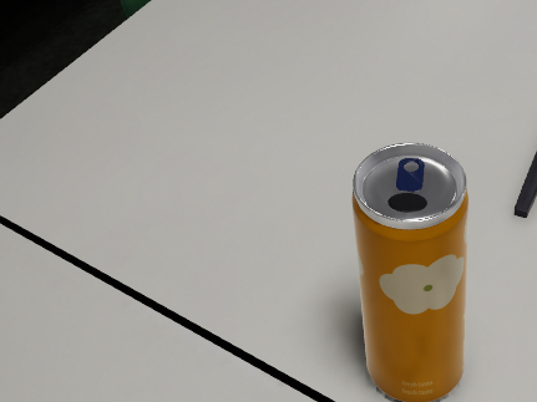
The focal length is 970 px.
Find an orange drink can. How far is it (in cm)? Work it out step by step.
Position in the image: (408, 339)
Edge pixels: (358, 273), (467, 273)
Size in the image = 467 - 358 = 109 px
True size ~ 5.6 cm
Depth = focal length * true size / size in the image = 970 * 5.6 / 109 = 49.8 cm
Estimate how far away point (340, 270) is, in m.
0.640
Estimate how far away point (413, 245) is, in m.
0.465
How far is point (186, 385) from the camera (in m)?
0.589
